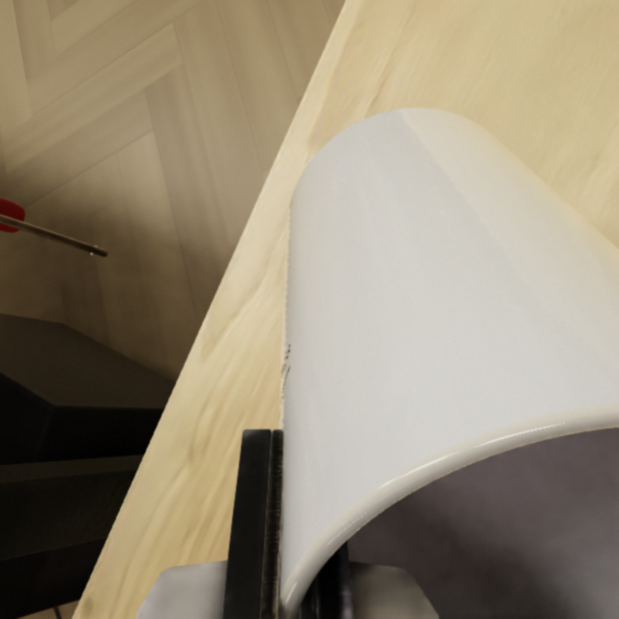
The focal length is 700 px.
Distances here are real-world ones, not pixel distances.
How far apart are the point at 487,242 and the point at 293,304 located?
0.148 feet

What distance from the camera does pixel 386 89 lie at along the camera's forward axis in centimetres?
26.7

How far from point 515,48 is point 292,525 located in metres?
0.21

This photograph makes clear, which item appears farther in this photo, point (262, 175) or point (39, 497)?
point (262, 175)

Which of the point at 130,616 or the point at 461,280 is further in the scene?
the point at 130,616

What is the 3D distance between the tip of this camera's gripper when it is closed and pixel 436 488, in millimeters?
55

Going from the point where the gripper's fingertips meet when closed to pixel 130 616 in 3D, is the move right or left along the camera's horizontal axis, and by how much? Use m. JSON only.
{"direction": "left", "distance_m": 0.070}

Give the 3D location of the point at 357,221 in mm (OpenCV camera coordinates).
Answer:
(9, -18, 138)

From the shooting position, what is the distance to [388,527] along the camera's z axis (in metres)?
0.15

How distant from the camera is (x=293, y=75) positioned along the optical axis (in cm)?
112.3

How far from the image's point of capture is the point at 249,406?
0.27 meters

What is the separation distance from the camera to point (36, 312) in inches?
51.72

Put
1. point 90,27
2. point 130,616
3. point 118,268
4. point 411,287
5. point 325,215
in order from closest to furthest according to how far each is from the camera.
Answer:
point 411,287 → point 325,215 → point 130,616 → point 118,268 → point 90,27

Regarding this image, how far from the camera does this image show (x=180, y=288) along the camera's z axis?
3.815ft

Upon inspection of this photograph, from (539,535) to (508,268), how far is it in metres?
0.08

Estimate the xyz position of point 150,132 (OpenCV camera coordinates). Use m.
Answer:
(-0.286, -0.319, 1.250)

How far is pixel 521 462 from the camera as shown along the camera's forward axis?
0.17 meters

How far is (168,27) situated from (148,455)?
3.773 feet

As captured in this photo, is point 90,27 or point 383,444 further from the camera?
point 90,27

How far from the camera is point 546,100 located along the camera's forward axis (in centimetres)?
23.7

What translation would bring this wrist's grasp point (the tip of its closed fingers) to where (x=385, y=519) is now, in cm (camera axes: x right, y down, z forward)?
(2.0, 1.9, 3.0)

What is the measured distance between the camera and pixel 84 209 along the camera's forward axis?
1.30 m

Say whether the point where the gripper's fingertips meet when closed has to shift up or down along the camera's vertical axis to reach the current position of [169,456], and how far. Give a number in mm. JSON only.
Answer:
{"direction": "down", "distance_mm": 32}

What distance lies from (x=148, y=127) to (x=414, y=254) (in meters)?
1.22

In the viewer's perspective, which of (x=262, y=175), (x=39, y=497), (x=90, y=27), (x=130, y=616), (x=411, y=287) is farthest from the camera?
(x=90, y=27)

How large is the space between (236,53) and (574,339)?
119.4 cm

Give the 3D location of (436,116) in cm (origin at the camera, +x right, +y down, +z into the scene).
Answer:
(3.2, -4.9, 17.7)
